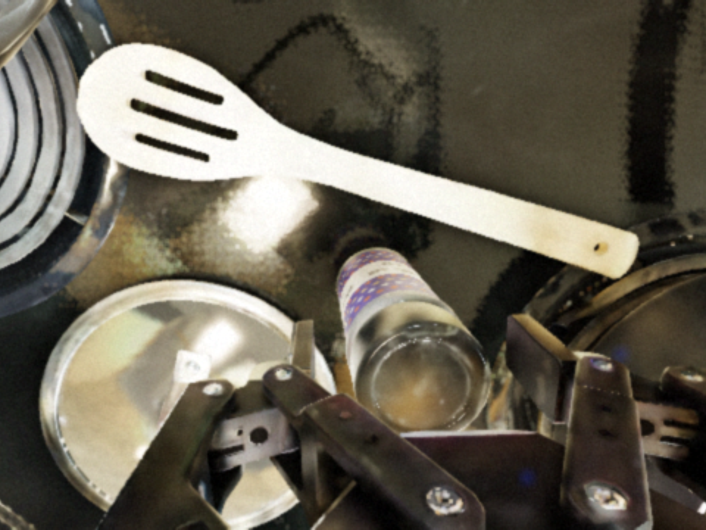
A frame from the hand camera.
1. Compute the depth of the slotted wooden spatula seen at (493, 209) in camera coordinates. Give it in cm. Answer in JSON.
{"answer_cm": 22.8}
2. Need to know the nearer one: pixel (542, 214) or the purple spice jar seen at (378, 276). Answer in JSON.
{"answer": "purple spice jar seen at (378, 276)"}
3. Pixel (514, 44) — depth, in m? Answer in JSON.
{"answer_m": 0.216}
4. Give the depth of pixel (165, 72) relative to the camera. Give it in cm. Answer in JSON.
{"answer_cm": 19.6}
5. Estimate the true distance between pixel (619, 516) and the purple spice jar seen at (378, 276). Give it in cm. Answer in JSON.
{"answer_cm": 12.3}
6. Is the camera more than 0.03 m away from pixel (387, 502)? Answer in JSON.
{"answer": true}
